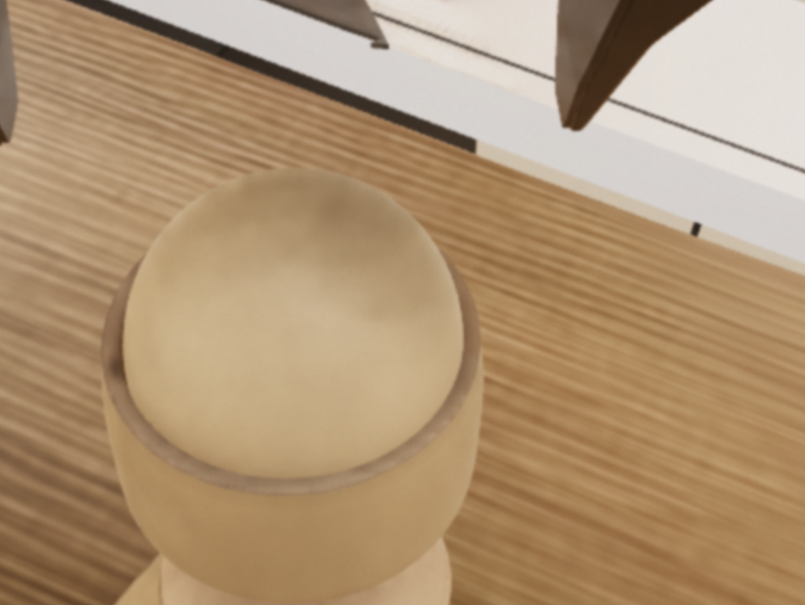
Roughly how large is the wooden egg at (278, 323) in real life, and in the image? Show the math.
Actual size: about 4.0 cm
Opposite edges: (123, 323), (461, 323)
Apparent size = 461 - 123 = 338 px
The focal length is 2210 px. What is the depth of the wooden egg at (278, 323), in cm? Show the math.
Depth = focal length * actual size / apparent size = 2210 * 4.0 / 338 = 26.2 cm
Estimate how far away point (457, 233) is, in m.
0.461
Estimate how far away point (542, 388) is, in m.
0.435
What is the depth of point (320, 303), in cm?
25.3
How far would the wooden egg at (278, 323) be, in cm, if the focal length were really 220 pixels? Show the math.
Depth = focal length * actual size / apparent size = 220 * 4.0 / 338 = 2.6 cm
